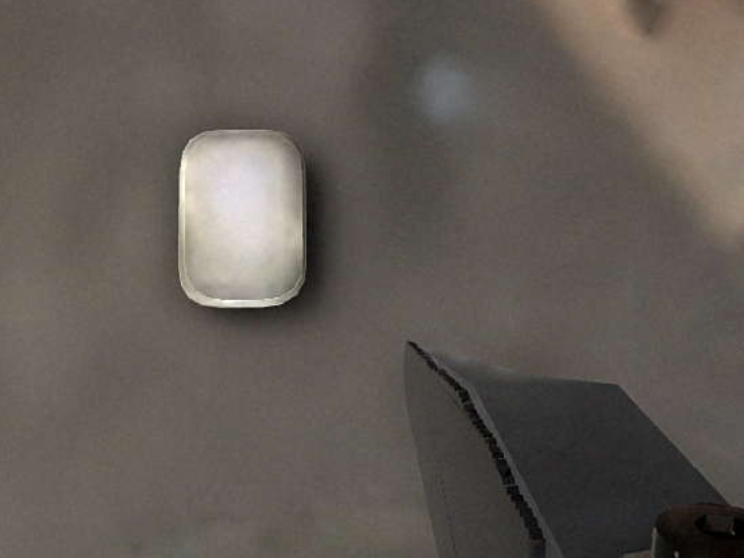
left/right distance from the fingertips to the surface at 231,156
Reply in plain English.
3 millimeters to the right, roughly.

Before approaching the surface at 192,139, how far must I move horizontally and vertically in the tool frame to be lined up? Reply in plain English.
Go 3 millimeters to the left and 20 millimeters up.

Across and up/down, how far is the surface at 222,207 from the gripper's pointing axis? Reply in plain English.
The in-plane displacement from the gripper axis to the surface at 222,207 amounts to 2 millimeters to the right and 12 millimeters up.

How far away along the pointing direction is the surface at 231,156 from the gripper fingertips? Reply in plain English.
Roughly 34 millimeters.

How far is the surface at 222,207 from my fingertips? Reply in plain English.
The gap is 34 millimeters.

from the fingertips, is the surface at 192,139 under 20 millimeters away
No.

